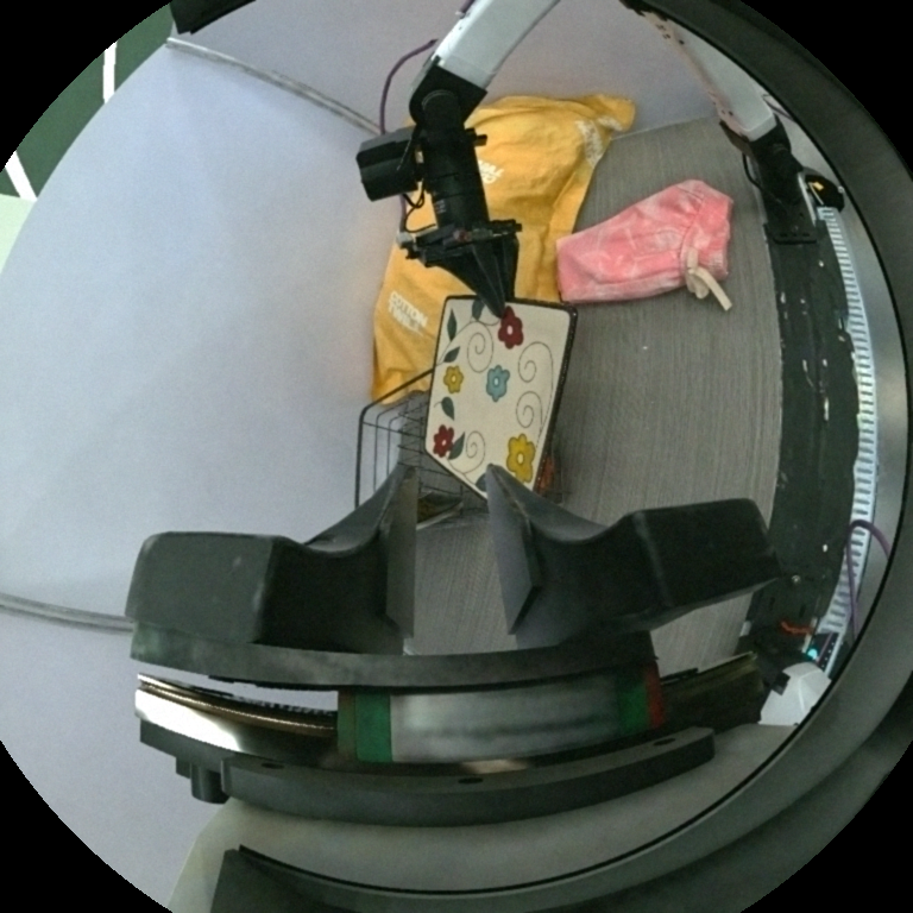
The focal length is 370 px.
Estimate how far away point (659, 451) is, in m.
0.42
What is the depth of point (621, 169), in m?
0.50
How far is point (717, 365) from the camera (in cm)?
37.3
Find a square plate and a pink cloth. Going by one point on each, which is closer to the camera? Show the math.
Square plate: at (511, 402), depth ≈ 36.4 cm
Pink cloth: at (602, 260), depth ≈ 47.4 cm
Depths: 36.4 < 47.4
Closer to the camera: square plate
